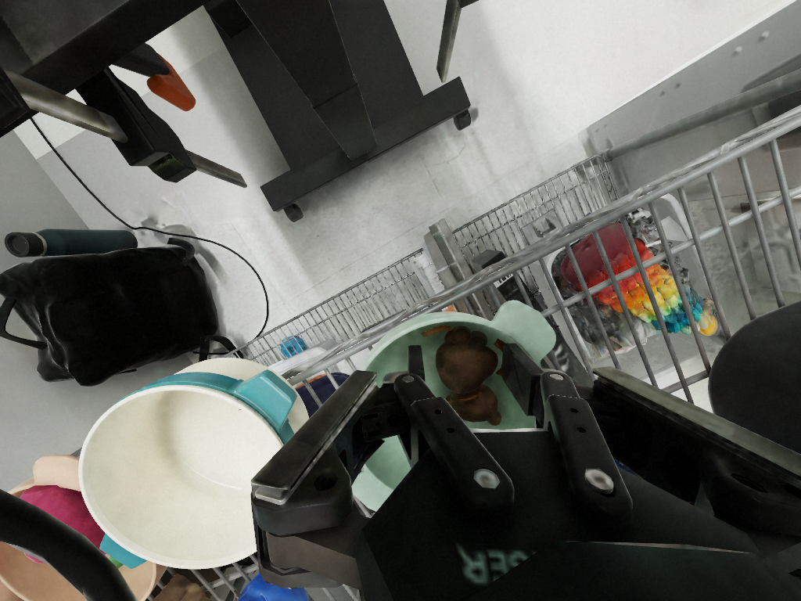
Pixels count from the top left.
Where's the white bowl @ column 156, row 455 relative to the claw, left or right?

I'd say left.

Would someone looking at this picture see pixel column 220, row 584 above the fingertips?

No.

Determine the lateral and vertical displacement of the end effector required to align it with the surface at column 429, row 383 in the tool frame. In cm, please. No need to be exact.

You'd move 1 cm left and 4 cm down.

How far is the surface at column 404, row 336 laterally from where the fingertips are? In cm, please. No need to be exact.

Should be 3 cm left.

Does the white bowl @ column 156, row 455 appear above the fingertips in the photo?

No.

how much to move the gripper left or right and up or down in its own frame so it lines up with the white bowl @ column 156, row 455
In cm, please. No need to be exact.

Shift 22 cm left and 9 cm down.

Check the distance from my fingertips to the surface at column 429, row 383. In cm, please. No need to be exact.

It measures 6 cm.

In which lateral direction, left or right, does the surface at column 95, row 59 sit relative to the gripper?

That's left.

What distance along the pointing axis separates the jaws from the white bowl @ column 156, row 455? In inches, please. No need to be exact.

1 in in the pointing direction.

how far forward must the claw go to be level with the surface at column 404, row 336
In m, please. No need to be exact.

0.04 m ahead.

